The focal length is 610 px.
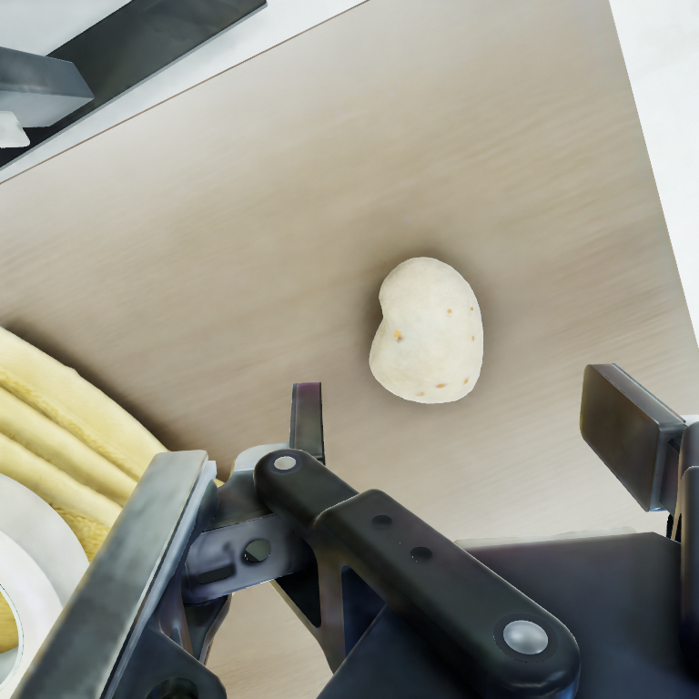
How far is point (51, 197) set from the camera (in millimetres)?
219

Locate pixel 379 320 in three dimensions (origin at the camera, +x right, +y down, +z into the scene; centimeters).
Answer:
(1.2, -1.1, 24.0)

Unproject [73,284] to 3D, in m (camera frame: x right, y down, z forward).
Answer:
(-0.104, -0.024, 0.230)

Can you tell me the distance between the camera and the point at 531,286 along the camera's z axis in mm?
238

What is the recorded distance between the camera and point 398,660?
76 mm

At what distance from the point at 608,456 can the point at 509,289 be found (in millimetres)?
100

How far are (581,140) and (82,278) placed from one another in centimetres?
19.0

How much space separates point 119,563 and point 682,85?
1022mm

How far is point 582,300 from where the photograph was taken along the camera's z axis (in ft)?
0.791

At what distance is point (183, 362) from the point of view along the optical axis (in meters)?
0.243

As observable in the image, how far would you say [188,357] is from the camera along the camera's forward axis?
24.2 cm

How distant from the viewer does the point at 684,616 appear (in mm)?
73

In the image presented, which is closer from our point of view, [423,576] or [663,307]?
[423,576]

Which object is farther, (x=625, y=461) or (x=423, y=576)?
(x=625, y=461)

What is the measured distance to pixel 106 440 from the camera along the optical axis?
24.5cm

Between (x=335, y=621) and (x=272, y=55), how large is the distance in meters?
0.180
